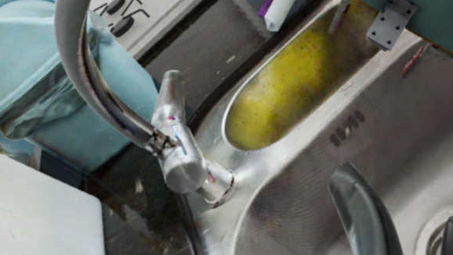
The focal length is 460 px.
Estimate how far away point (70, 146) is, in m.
0.74
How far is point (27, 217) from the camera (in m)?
0.56
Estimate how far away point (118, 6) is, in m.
1.44
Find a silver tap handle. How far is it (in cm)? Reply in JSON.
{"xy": [168, 113], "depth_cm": 60.0}
